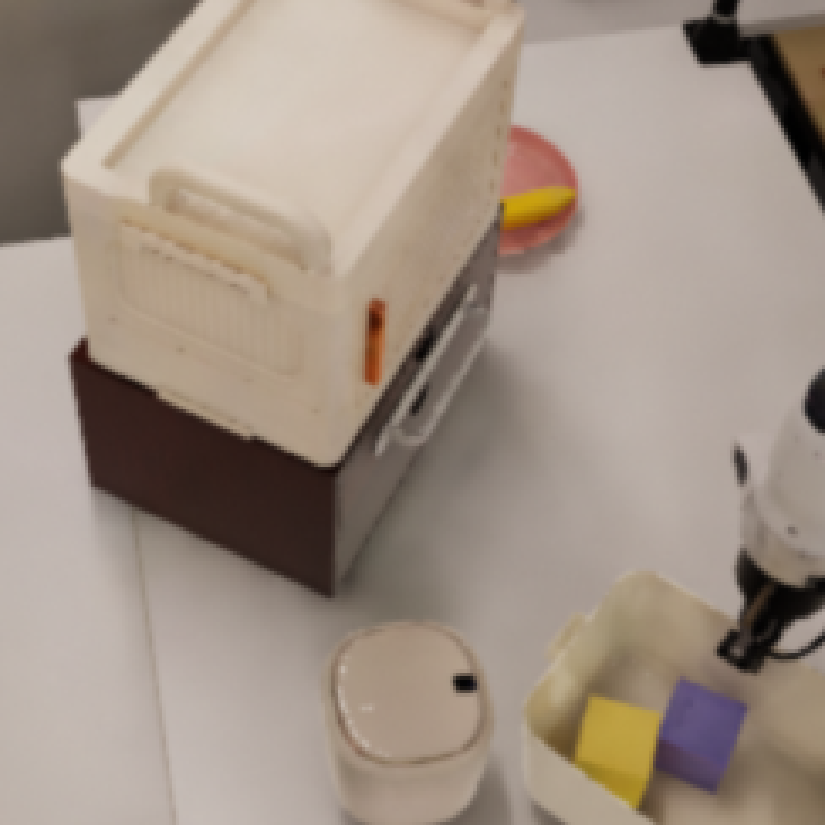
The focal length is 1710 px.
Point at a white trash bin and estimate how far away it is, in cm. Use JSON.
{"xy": [414, 674], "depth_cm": 138.9}
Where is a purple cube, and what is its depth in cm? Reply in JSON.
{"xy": [691, 708], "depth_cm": 142.7}
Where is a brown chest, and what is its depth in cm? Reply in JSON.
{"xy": [184, 471], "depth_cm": 155.5}
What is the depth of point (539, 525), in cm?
164.1
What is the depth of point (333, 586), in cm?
157.0
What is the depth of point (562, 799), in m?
1.380
